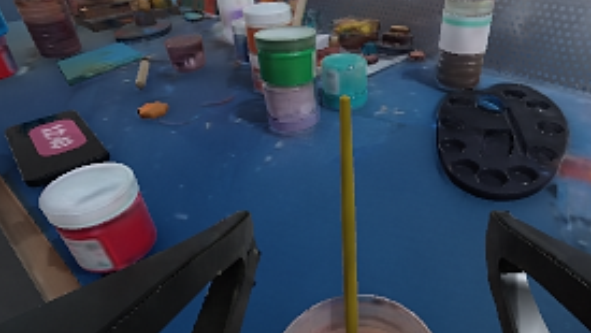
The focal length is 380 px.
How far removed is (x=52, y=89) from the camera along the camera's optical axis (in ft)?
2.110

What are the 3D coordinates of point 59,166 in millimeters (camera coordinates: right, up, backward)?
(-224, -2, -431)

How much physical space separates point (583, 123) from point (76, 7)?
38.31 inches

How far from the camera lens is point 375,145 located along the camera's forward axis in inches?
16.34

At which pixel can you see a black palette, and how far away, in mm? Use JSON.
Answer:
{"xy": [519, 138], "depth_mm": 381}

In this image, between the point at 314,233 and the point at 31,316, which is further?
the point at 314,233

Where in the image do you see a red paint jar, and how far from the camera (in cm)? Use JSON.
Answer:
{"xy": [123, 235], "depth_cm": 29.5}

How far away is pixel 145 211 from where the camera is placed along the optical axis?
31.4 cm

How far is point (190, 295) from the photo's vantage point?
0.077 metres

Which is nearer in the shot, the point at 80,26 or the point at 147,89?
the point at 147,89

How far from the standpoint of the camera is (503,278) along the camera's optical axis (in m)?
0.090

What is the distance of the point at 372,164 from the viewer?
385 millimetres

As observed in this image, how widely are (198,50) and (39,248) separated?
381 millimetres

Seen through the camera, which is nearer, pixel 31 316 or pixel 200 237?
pixel 31 316

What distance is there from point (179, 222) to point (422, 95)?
34.5 cm

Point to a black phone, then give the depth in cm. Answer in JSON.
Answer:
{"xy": [67, 132], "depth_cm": 49.4}

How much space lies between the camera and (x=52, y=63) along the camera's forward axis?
74.8 centimetres

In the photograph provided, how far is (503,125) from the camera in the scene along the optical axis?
1.308 feet

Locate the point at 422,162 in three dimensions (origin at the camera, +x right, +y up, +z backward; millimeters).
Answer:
(134, 4, -377)

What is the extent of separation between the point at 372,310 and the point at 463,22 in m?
0.426
